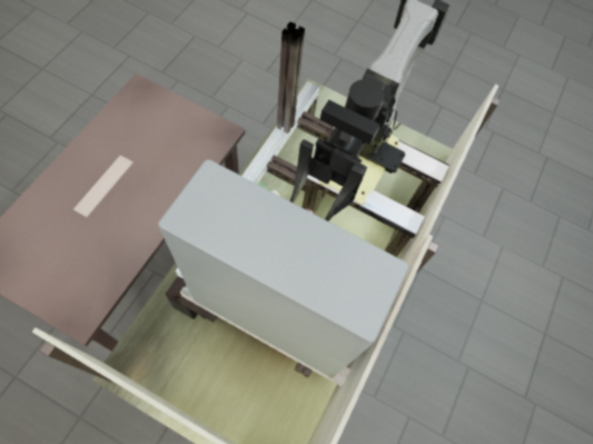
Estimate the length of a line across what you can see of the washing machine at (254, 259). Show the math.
Actual size ≈ 37.5 cm
Endpoints: (165, 212), (381, 326)
Size in the image = √((381 - 165)² + (326 - 212)²) = 244 px
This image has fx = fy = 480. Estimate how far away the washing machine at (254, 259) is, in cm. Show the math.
Depth = focal length × actual size / size in the image = 480 × 37.5 / 244 = 73.8 cm
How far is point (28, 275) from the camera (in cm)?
130.3
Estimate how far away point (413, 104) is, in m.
2.61
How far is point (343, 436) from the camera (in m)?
1.89
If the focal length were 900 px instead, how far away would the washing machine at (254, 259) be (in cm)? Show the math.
Depth = focal length × actual size / size in the image = 900 × 37.5 / 244 = 138.3 cm
